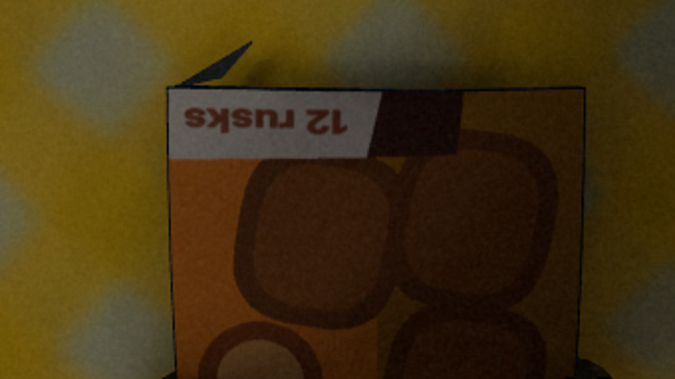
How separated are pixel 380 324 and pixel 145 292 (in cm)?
7.6

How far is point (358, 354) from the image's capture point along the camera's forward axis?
0.118 meters

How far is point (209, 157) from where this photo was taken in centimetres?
11.8

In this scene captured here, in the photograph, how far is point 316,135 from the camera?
11.6 centimetres

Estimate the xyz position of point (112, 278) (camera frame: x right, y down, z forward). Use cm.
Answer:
(-6.2, 2.5, 16.1)

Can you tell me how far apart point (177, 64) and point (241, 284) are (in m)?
0.067

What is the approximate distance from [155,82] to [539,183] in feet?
0.335

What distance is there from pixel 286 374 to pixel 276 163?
0.045 m

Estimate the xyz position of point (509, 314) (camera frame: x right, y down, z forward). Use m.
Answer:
(0.037, 0.027, 0.116)

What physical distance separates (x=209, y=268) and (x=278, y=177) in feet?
0.079

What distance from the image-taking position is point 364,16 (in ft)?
0.495

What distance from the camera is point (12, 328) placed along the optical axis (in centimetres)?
16.4

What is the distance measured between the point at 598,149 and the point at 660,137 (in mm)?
17

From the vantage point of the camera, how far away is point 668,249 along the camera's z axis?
6.00 inches

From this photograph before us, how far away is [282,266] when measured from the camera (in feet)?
0.389

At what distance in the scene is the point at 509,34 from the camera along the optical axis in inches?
5.88

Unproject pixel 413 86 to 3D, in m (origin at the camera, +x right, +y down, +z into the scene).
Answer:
(0.021, -0.028, 0.152)

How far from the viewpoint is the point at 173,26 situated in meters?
0.154
